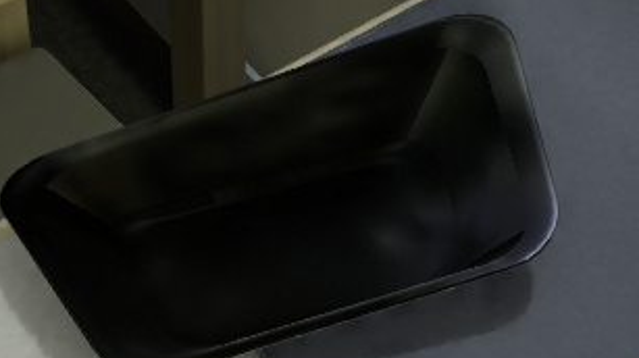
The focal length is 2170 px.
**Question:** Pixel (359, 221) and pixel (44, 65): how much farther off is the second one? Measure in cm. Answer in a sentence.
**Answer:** The range offset of pixel (44, 65) beyond pixel (359, 221) is 46.0 centimetres.

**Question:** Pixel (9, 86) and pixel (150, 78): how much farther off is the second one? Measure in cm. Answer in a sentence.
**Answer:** The range offset of pixel (150, 78) beyond pixel (9, 86) is 63.8 centimetres.

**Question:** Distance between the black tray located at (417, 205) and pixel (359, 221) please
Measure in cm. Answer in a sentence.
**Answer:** Measured point to point, the black tray located at (417, 205) and pixel (359, 221) are 2.8 centimetres apart.

